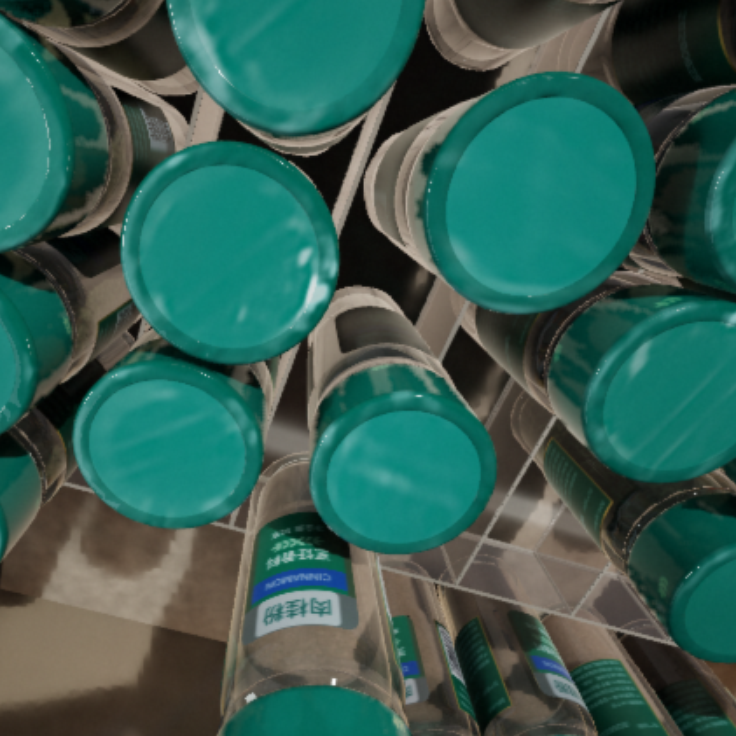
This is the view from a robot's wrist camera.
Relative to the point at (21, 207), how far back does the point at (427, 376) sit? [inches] Depth difference is 1.3 inches.
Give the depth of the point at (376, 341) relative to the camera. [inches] Approximately 5.6 inches.
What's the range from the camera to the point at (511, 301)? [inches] It's about 4.2 inches away.
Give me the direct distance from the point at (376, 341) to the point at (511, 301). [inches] approx 1.8 inches
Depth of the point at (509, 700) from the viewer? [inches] I'd say 7.9 inches.
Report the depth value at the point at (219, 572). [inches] Around 10.4 inches.
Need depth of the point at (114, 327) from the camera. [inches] I'd say 5.8 inches.
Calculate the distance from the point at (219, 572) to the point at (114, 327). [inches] They're about 6.6 inches apart.
